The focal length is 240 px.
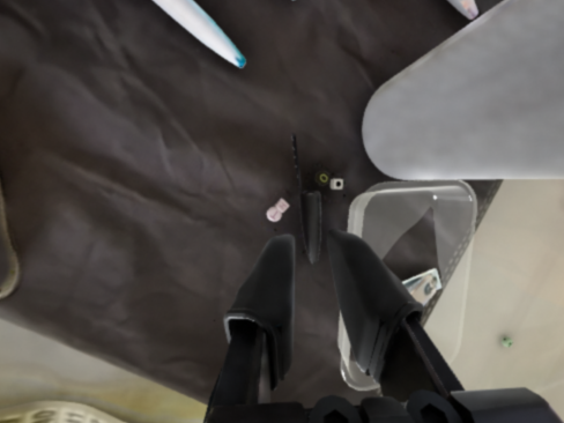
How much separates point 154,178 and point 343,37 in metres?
0.104

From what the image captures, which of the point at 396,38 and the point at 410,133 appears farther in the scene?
the point at 396,38

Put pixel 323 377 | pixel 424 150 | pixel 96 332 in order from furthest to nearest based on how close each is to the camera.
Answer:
pixel 323 377 > pixel 96 332 > pixel 424 150

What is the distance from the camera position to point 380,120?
3.59 inches

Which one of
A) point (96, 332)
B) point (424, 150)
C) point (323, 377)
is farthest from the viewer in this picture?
point (323, 377)

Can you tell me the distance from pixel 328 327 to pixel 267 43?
0.449 feet

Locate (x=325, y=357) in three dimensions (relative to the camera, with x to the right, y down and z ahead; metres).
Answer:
(0.024, 0.076, 0.118)

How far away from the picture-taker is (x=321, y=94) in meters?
0.109

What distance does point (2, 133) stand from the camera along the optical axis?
9.4cm

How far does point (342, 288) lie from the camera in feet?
0.245

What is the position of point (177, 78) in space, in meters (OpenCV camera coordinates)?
(-0.040, -0.053, 0.100)

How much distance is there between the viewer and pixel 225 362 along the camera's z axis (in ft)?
0.164

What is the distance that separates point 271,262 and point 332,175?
64mm

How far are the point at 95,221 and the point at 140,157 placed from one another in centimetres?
3.0

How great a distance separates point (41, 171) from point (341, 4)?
140 millimetres

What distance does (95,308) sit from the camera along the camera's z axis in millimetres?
98

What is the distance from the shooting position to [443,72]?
0.203ft

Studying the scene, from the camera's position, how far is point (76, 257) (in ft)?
0.321

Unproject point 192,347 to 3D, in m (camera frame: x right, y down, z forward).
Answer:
(-0.037, 0.059, 0.105)

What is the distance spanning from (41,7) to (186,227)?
8.9 centimetres

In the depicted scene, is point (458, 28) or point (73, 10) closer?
point (73, 10)

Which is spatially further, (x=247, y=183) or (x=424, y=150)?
(x=247, y=183)

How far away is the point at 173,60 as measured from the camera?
0.099 m
